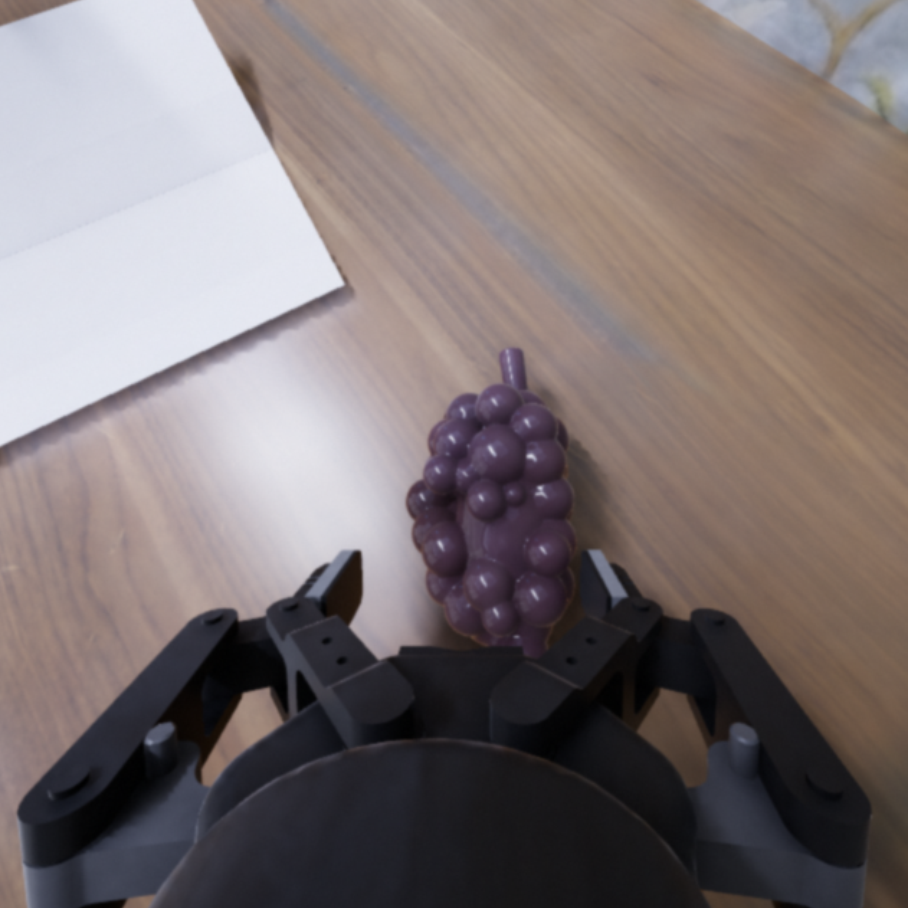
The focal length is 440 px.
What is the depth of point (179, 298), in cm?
27.0
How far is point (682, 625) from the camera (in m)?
0.12
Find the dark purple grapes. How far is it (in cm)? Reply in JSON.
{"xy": [482, 527], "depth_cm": 17.4}
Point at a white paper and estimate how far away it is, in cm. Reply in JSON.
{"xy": [5, 105], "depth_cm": 28.7}
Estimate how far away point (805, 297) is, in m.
0.26
